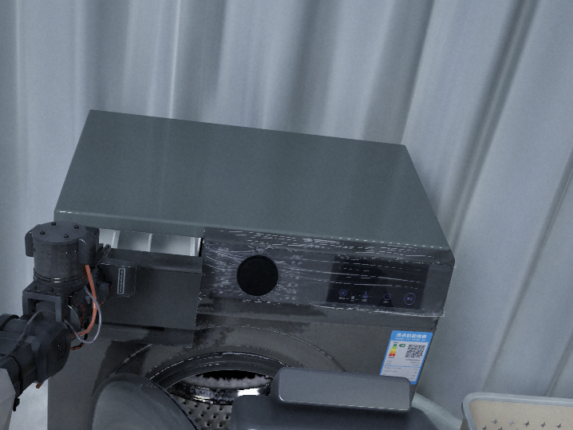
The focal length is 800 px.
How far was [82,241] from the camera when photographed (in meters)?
0.86

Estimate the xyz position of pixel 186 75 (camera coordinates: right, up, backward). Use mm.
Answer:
(-197, 274, -1570)

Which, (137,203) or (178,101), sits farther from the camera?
(178,101)

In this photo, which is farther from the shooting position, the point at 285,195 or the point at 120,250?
the point at 285,195

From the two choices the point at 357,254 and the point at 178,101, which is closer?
the point at 357,254

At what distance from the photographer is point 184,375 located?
1267 millimetres

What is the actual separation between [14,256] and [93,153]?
57.6 cm

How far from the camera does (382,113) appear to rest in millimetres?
1661

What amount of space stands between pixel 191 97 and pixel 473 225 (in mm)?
741

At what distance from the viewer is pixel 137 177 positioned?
1.27 m

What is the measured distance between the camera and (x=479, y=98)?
1625 millimetres

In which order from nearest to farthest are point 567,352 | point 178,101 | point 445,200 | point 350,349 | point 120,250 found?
point 120,250 < point 350,349 < point 178,101 < point 445,200 < point 567,352

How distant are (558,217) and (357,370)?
84.2cm

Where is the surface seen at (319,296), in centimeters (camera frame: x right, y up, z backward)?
(4.9, -12.1, -119.6)

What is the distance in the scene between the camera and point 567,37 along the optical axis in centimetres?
161.1

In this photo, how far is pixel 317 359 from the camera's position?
1279mm

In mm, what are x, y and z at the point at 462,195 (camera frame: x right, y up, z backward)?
(395, 43, -1797)

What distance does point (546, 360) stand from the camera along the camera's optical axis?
202.9 centimetres

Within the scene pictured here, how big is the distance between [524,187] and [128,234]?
0.92m

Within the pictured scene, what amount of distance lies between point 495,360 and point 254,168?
3.206 ft

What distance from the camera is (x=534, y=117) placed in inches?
67.37

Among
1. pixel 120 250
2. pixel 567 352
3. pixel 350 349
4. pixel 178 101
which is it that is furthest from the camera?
pixel 567 352

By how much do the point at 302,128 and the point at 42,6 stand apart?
0.56 metres
